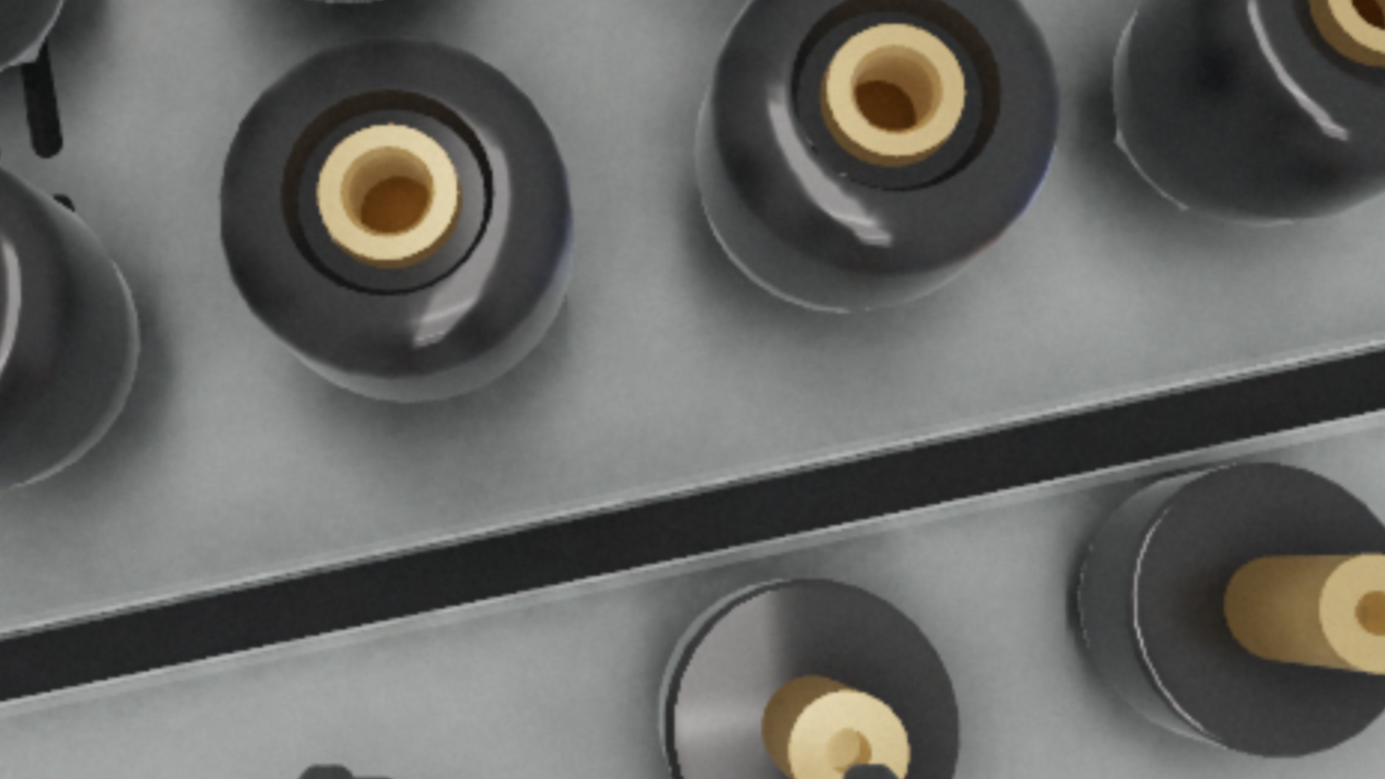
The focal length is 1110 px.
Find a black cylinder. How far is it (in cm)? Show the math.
Location: (885, 73)
Opposite edges: (747, 0), (993, 246)
Size in pixels = √((993 - 747)² + (246 - 0)²) = 348 px
Actual size ≈ 3.1 cm
Distance = focal length · actual size / size in pixels = 1110 · 3.1 / 348 = 9.9 cm
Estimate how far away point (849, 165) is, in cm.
9.7
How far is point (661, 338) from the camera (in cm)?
12.6
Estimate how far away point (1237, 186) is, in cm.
10.7
